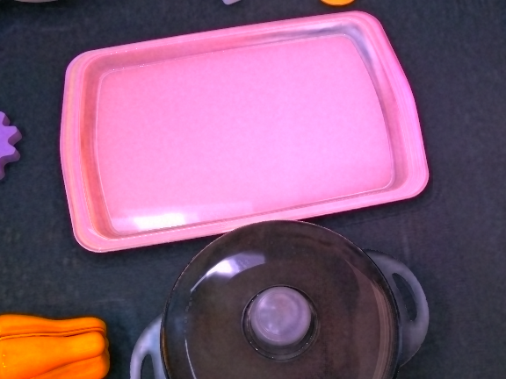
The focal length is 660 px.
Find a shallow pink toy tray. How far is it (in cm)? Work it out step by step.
Location: (183, 160)
Endpoints: (60, 157), (413, 99)
Apparent size = √((413 - 60)² + (157 - 99)²) = 358 px
Physical size ≈ 22.8 cm
Depth = focal length · physical size / apparent size = 660 · 22.8 / 358 = 42.0 cm
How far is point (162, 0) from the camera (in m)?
0.483
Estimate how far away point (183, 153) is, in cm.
42.3
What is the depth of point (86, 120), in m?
0.428
